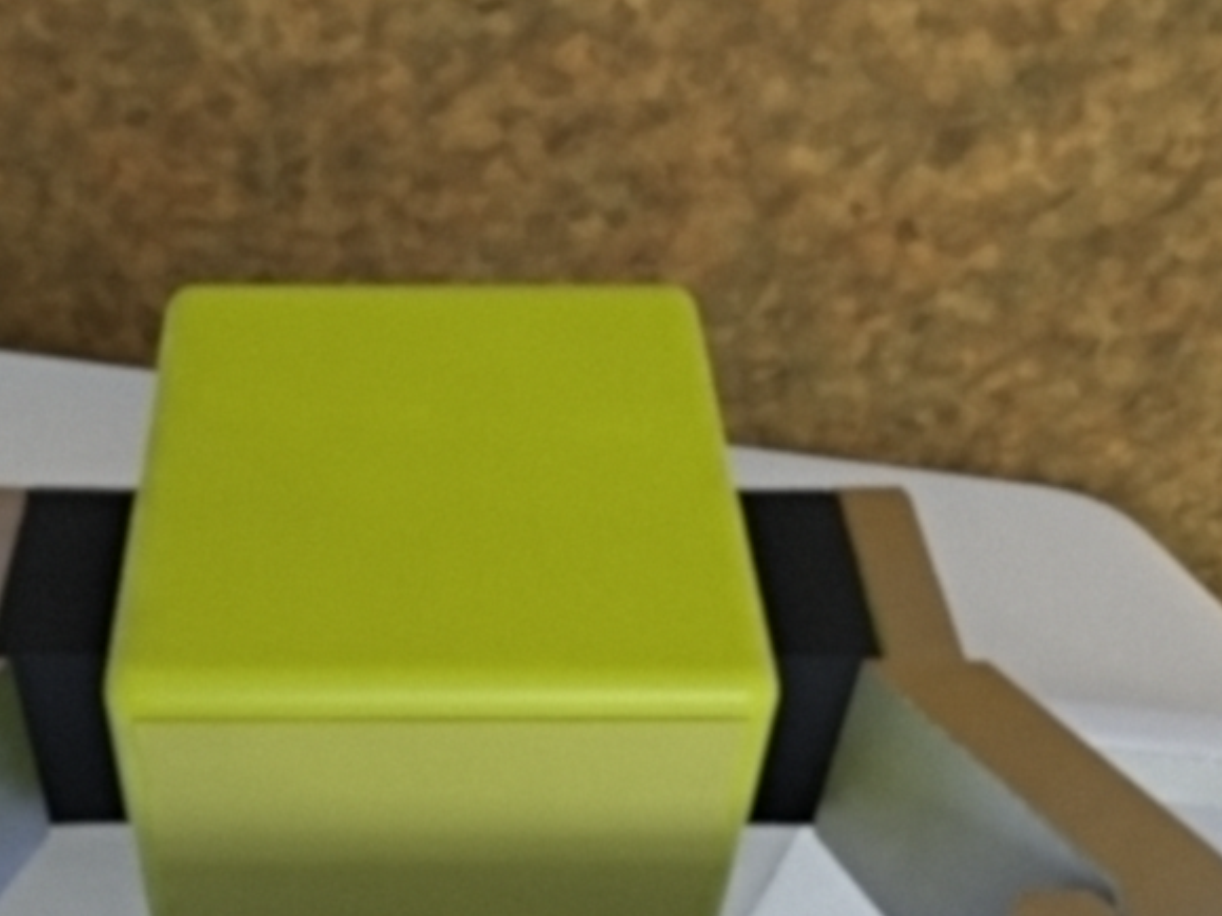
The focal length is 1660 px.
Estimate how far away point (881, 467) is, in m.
0.339
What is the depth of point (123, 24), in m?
0.277
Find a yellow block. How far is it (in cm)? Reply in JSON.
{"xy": [465, 817], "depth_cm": 9.3}
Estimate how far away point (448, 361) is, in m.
0.106
